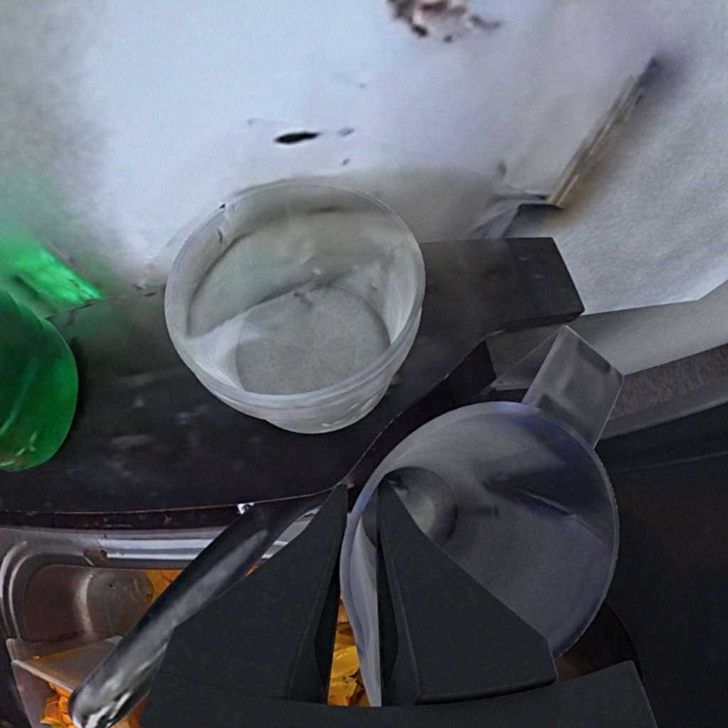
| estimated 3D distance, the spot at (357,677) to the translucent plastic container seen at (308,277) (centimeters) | 42.3 |
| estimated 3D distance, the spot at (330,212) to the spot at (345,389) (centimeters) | 7.8 |
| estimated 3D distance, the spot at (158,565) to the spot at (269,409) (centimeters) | 30.7 |
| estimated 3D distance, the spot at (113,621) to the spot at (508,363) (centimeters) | 78.6 |
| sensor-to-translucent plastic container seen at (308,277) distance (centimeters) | 18.7 |
